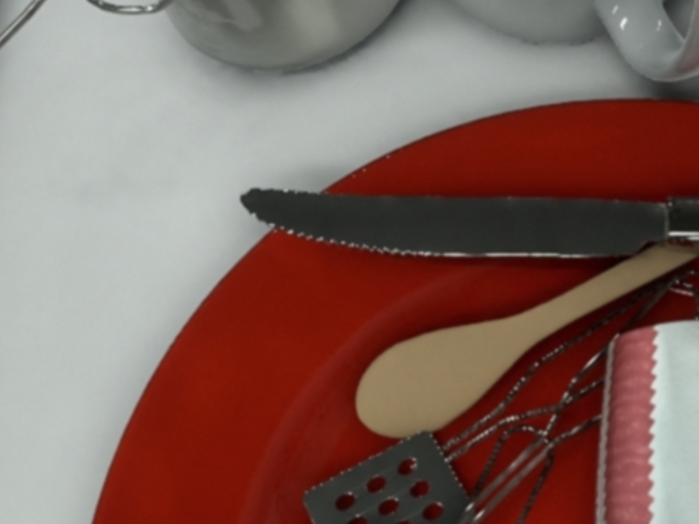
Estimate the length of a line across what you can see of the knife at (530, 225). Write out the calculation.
Real size ≈ 1.6 cm
Edge pixels: (530, 197), (530, 256)
Size in the image = 256 - 197 = 59 px
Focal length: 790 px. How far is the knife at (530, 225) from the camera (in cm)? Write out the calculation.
Distance = focal length · real size / size in the image = 790 · 1.6 / 59 = 21.4 cm
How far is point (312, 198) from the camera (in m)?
0.213
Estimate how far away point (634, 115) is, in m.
0.206
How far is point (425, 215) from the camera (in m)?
0.205
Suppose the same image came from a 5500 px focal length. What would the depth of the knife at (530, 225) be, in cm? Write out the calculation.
Distance = focal length · real size / size in the image = 5500 · 1.6 / 59 = 149.2 cm
